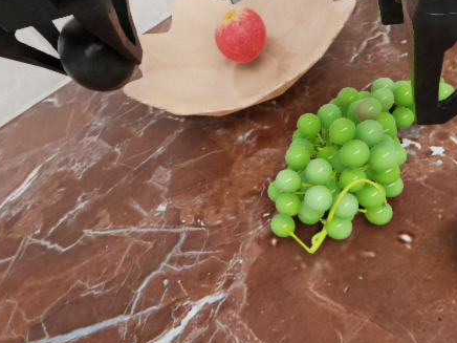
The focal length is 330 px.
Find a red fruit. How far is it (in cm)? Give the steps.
Location: (235, 25)
Endpoints: (214, 34), (266, 34)
Apparent size = 266 - 214 = 52 px
Physical size ≈ 5.8 cm
Distance = focal length · physical size / apparent size = 330 · 5.8 / 52 = 36.8 cm
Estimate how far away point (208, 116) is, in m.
0.39
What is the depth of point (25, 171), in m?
0.45
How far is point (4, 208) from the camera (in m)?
0.42
